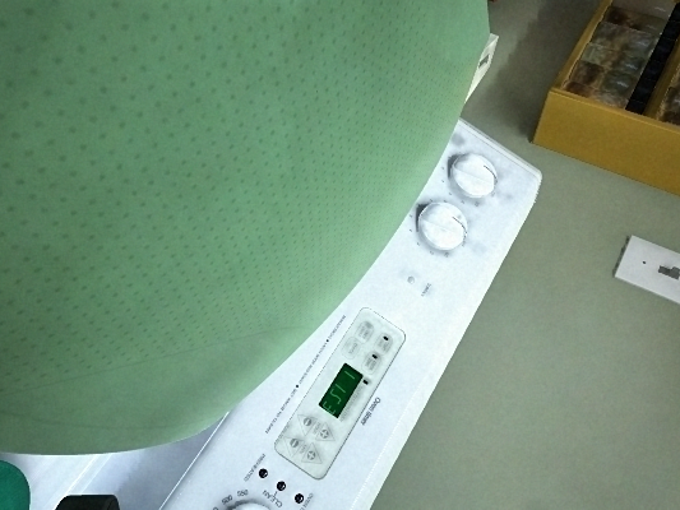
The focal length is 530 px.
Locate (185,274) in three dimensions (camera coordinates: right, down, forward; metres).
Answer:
(-0.033, 0.004, 0.115)

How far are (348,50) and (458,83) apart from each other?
8.5cm

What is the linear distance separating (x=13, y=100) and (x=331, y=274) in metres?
0.125

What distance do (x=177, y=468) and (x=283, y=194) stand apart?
1.418ft

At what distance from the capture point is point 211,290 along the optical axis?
0.410 feet

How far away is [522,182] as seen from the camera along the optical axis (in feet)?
1.915

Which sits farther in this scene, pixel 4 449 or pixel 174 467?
pixel 174 467

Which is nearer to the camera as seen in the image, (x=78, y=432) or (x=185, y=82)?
(x=185, y=82)

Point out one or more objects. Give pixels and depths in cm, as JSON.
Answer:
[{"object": "stove knob", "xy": [436, 219], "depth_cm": 52.3}]

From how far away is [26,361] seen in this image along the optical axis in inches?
3.93

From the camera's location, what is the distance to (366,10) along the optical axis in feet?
0.362

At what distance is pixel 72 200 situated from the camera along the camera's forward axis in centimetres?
8.4

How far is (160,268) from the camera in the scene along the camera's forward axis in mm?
108

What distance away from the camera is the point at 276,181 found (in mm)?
118

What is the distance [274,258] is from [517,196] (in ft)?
1.608

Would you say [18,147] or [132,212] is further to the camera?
[132,212]

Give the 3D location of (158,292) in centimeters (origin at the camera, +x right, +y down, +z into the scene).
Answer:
(-3.8, 0.8, 11.2)

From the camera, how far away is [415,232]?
0.535 meters
